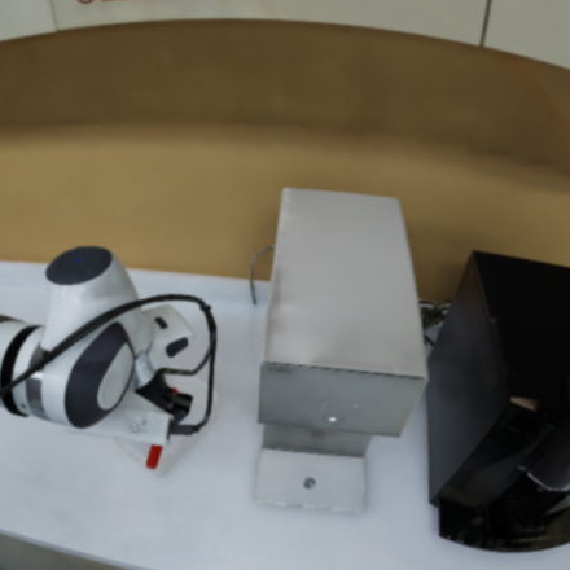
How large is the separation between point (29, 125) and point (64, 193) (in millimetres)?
171

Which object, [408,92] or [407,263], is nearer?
[407,263]

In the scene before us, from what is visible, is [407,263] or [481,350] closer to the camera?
[407,263]

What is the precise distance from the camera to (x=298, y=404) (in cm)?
54.9

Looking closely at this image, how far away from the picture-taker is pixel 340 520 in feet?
2.458

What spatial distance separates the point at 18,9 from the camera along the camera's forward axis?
1.320 ft

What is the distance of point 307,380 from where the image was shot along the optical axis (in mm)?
515

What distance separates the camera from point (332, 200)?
71.6 cm

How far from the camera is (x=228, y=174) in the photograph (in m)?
0.896

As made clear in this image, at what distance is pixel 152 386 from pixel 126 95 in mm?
517

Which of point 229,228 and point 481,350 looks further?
point 229,228

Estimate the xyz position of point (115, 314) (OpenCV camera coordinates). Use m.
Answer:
(-0.150, 0.024, 0.422)

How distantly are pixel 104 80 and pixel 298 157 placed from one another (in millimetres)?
364

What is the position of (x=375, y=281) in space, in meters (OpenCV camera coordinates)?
(0.109, -0.005, 0.592)

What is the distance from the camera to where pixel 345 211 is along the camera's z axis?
0.696m

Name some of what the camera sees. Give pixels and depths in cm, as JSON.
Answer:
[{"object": "grey box", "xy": [273, 474], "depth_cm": 77.8}]

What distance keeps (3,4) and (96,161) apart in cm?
50.5

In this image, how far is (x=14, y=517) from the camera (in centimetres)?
69.3
